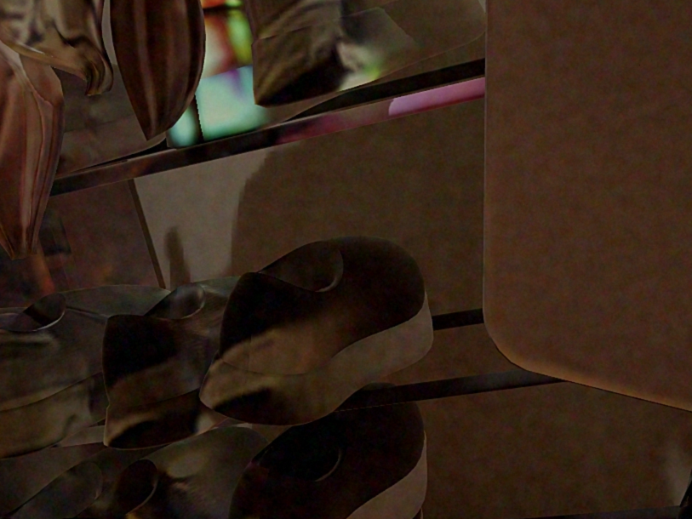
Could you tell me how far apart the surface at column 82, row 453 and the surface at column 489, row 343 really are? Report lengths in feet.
They're about 1.5 feet apart.
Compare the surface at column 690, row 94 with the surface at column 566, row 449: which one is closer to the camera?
The surface at column 690, row 94.
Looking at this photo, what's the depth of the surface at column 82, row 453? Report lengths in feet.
Somewhere near 5.2 feet.
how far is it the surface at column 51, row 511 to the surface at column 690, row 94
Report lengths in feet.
Around 2.7 feet, point to point.
